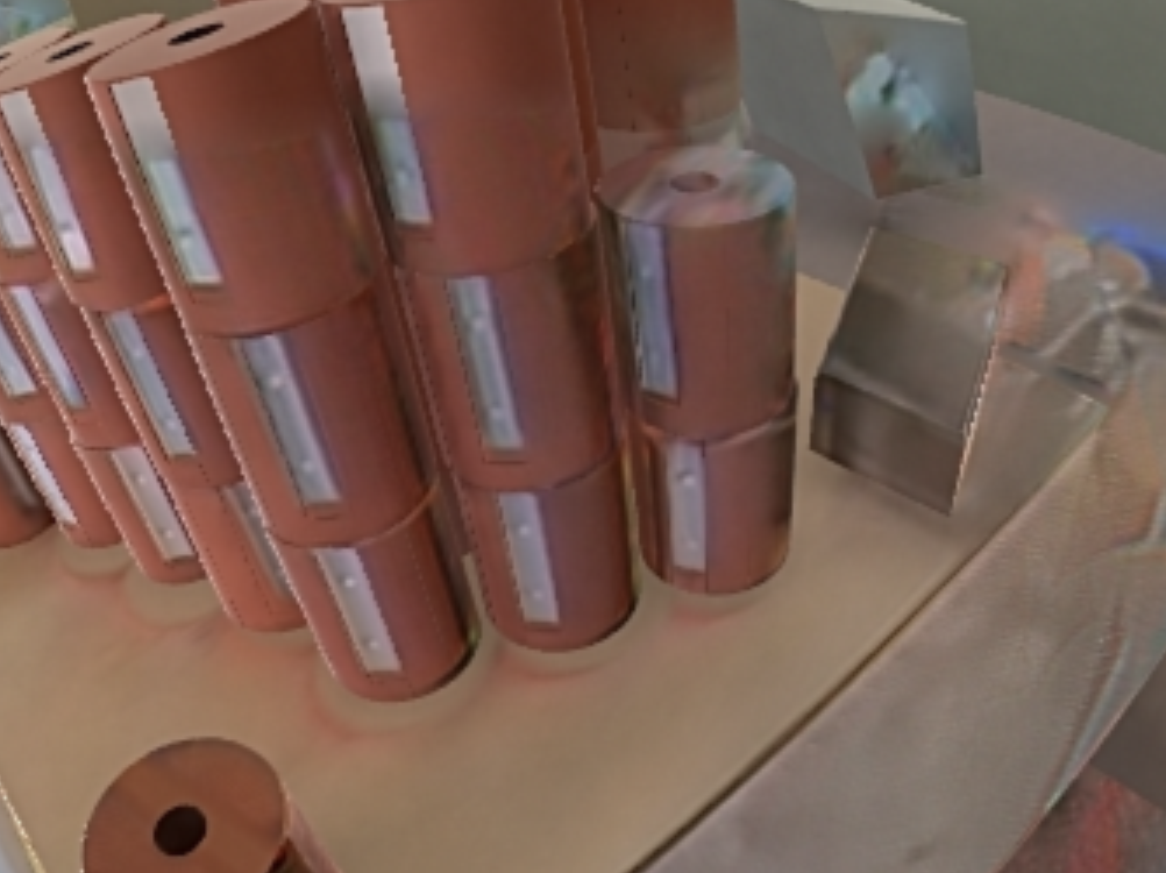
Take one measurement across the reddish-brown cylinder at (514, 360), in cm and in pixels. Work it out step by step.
True size ≈ 7.6 cm
Edge pixels: (423, 384), (612, 335)
Apparent size = √((612 - 423)² + (384 - 335)²) = 195 px
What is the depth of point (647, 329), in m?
0.372
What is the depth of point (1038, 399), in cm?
52.6
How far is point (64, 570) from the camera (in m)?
0.576
